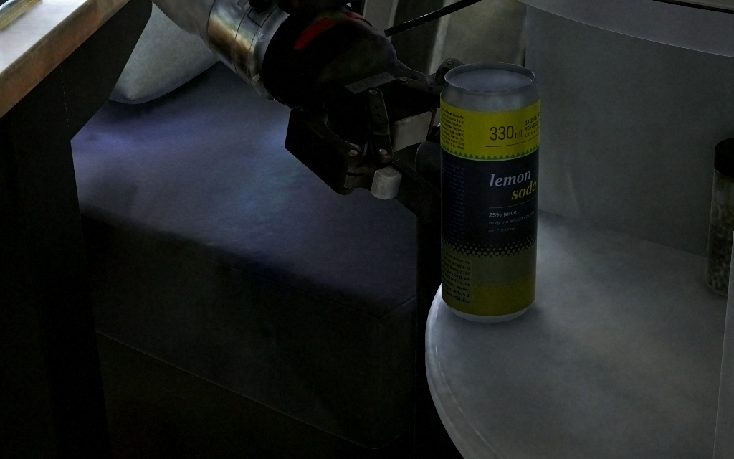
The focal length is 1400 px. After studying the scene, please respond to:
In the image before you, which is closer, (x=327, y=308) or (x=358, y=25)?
(x=358, y=25)

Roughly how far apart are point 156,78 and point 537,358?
0.964 metres

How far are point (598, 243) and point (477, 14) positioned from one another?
549 millimetres

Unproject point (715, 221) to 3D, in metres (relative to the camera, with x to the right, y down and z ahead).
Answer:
(0.210, -0.005, 0.841)

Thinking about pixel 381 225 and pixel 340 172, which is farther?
pixel 381 225

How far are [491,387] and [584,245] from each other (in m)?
0.191

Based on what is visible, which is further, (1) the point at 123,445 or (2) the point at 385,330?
(1) the point at 123,445

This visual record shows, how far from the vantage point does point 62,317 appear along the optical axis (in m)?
1.069

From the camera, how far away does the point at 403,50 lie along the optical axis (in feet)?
4.831

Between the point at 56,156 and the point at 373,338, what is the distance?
0.348 meters

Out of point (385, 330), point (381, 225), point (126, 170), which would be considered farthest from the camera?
point (126, 170)

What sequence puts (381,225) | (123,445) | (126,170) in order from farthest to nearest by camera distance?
1. (123,445)
2. (126,170)
3. (381,225)

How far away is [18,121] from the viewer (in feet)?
3.191

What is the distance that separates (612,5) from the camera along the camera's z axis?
54.6 centimetres

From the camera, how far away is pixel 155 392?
1569 mm

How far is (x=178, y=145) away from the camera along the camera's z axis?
161.0cm

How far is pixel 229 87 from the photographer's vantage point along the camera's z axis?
1.798 m

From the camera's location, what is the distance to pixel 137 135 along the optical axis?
1642 mm

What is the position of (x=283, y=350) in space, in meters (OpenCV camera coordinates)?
(-0.079, 0.114, 1.323)

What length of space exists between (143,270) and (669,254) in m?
0.652

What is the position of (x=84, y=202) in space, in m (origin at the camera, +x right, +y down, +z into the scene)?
(-0.296, -0.028, 1.464)

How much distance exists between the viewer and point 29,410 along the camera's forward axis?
3.470ft

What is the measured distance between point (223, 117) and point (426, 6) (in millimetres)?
353
